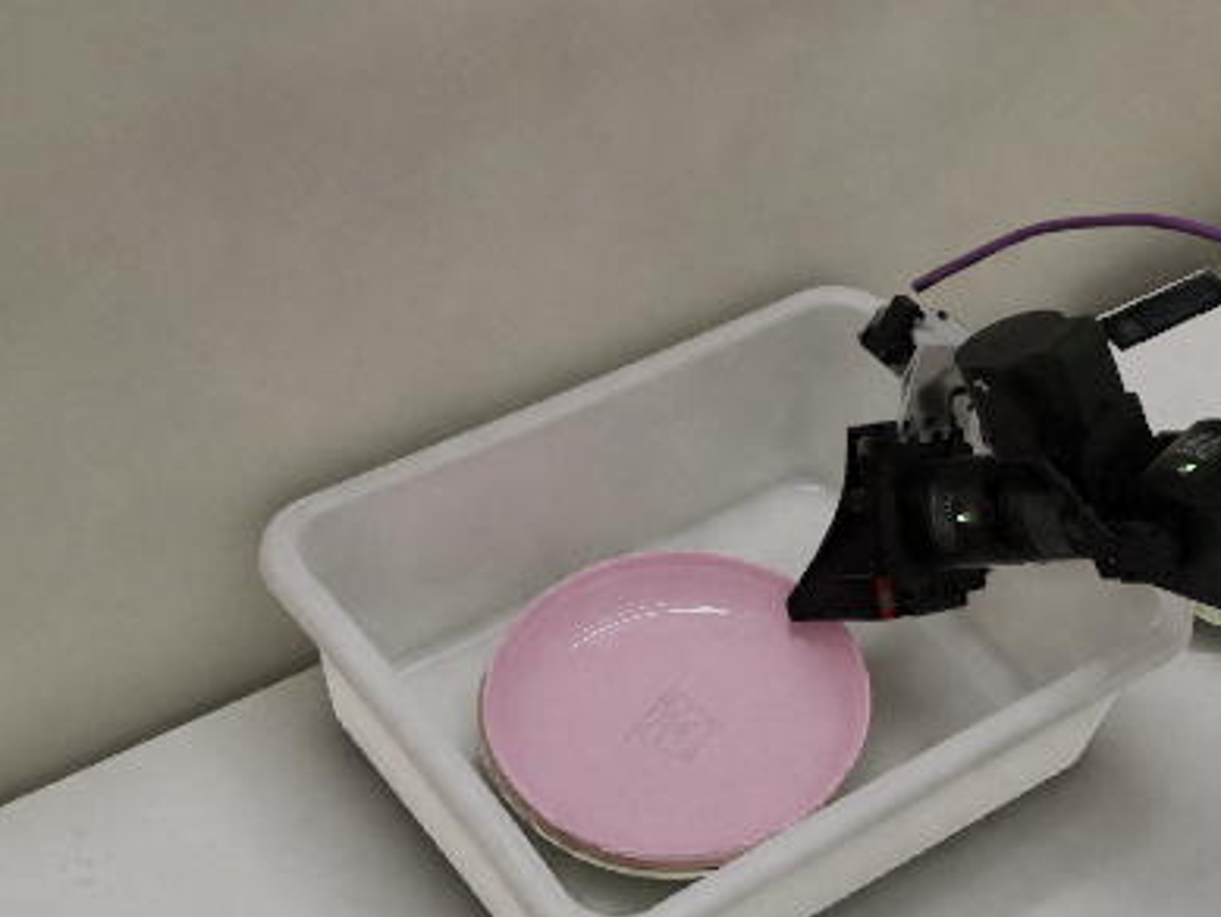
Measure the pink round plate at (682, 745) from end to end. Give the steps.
Physical size ≈ 19.8 cm
Edges: (484, 705), (868, 705)
Size in pixels = 868 - 484 = 384 px
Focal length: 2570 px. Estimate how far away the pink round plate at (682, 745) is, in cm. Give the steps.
Distance from the camera = focal length · physical size / size in pixels = 2570 · 19.8 / 384 = 132.5 cm
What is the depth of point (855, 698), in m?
1.341
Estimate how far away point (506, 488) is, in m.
1.355
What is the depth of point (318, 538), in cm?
128.5
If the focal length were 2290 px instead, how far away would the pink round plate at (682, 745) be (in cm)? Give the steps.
Distance from the camera = focal length · physical size / size in pixels = 2290 · 19.8 / 384 = 118.1 cm
